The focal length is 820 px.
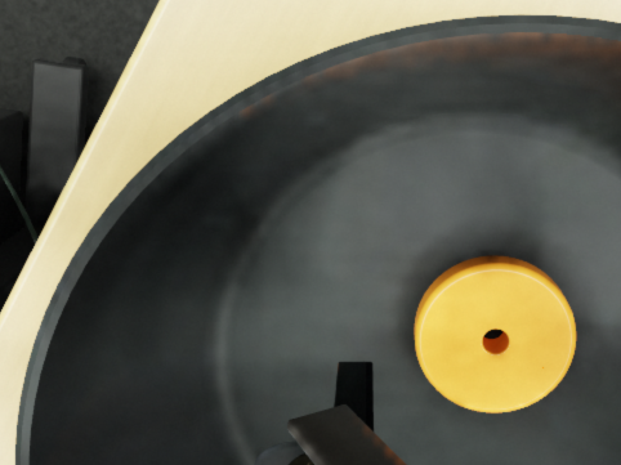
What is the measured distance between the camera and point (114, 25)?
1201 mm

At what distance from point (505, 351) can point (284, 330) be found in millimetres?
55

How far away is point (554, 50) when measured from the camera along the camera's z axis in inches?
5.71

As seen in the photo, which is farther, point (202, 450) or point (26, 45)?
point (26, 45)

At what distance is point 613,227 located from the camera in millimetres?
192

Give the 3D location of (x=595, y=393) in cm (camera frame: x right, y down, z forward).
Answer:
(7.1, 4.0, 20.3)

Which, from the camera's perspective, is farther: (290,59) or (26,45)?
(26,45)

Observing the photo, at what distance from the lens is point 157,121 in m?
0.201

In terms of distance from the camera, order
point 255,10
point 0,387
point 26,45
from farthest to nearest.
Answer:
point 26,45 → point 0,387 → point 255,10

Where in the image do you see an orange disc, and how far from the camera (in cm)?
(503, 385), 19.5 cm

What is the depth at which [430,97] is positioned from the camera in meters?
0.180

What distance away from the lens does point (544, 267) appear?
0.643ft

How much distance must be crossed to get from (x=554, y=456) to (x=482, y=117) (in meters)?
0.089

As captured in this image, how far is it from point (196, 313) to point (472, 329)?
6.6cm

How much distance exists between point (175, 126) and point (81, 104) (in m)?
0.968

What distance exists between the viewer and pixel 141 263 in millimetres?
167

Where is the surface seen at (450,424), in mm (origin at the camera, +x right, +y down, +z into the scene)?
(36, 49, 209)

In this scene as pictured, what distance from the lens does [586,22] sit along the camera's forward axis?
118 millimetres
